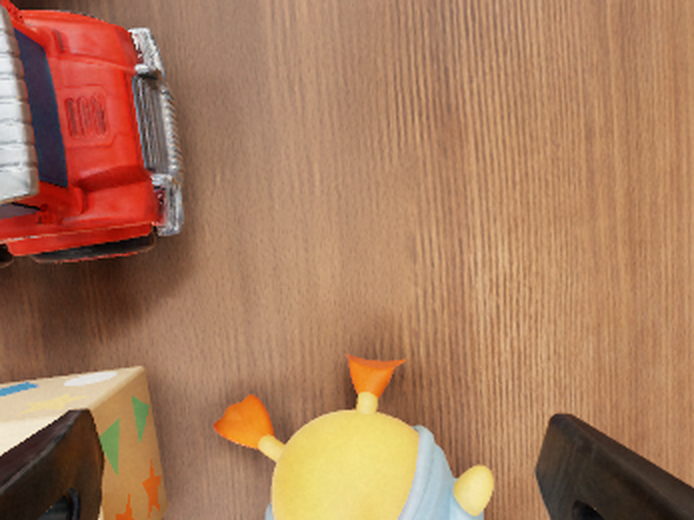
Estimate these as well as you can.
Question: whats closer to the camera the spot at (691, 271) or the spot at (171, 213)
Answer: the spot at (171, 213)

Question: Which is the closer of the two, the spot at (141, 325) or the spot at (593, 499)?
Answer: the spot at (593, 499)

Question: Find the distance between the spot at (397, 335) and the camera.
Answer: 178 millimetres

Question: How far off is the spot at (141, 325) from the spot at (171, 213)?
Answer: 46 millimetres

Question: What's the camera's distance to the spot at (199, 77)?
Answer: 171 millimetres

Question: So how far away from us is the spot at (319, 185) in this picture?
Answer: 175 millimetres

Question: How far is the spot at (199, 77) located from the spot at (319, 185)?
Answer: 49 millimetres

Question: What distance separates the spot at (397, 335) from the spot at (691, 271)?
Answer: 99 millimetres

